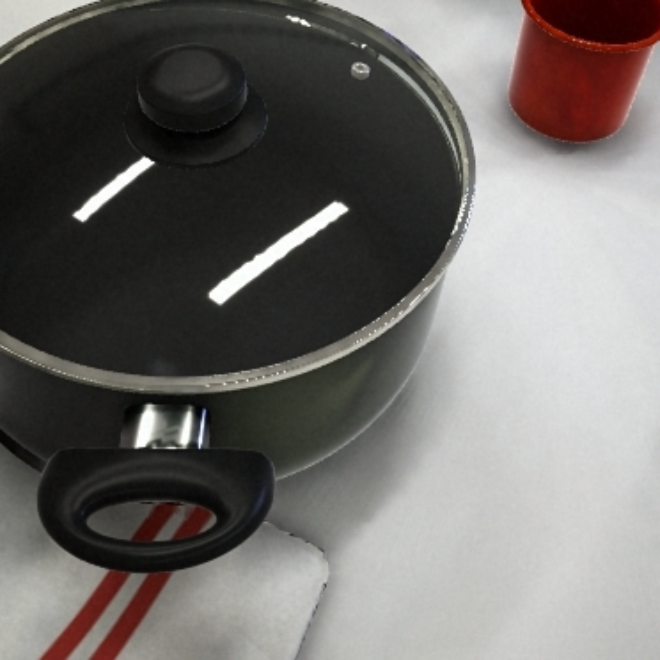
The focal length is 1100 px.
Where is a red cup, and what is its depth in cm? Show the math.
Position in the image: (611, 34)
Endpoints: (521, 20), (641, 78)
Span in the image = √((641 − 521)² + (78 − 20)²) = 133 px
Physical span ≈ 8.1 cm
Depth = focal length × physical span / span in the image = 1100 × 8.1 / 133 = 67.0 cm
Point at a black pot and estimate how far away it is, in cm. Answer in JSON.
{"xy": [96, 435], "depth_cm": 43.8}
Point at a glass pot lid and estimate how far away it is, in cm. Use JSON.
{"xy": [249, 188], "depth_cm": 45.1}
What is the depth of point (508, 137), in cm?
68.9
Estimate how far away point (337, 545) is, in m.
0.491
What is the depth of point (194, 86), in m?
0.446
